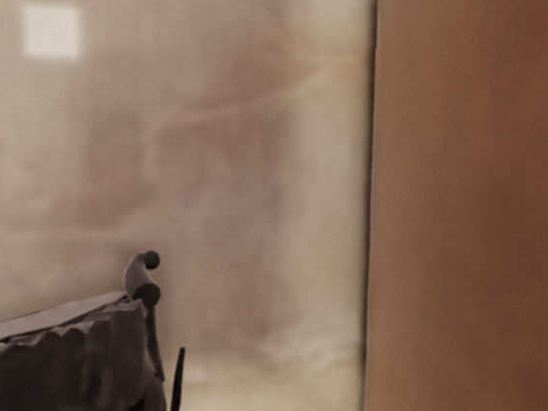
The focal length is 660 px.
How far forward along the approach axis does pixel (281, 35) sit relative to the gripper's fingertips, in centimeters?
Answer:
~3.9 centimeters
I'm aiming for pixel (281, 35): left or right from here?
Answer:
Left
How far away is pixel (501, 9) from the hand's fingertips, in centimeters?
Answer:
~3.7 centimeters
